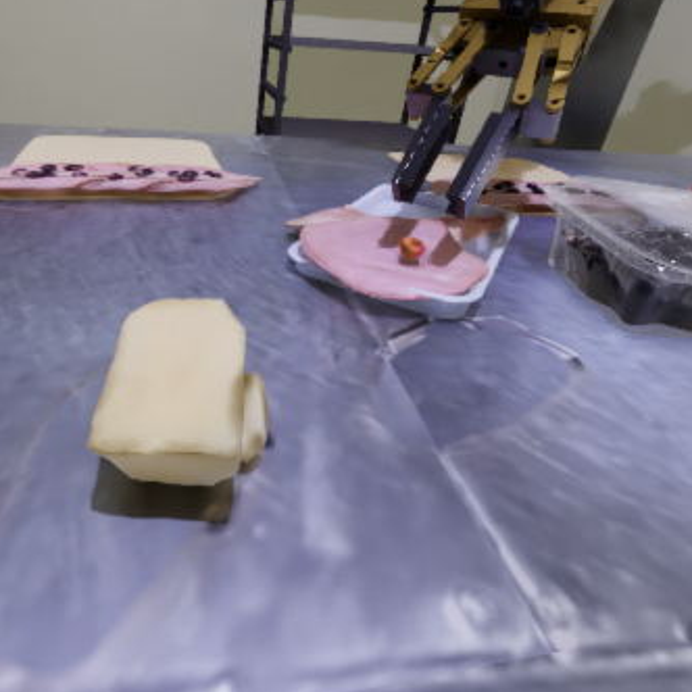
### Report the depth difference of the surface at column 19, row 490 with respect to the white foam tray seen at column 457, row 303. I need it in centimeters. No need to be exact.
Looks like -15 cm.

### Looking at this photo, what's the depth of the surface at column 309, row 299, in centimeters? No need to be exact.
It's roughly 32 cm from the lens.

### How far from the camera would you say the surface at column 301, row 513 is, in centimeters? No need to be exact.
I'd say 19 cm.

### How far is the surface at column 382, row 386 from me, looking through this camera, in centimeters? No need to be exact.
The depth is 26 cm.

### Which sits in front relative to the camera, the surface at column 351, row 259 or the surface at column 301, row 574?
That's the surface at column 301, row 574.

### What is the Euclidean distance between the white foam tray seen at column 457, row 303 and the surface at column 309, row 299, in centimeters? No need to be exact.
They're about 9 cm apart.

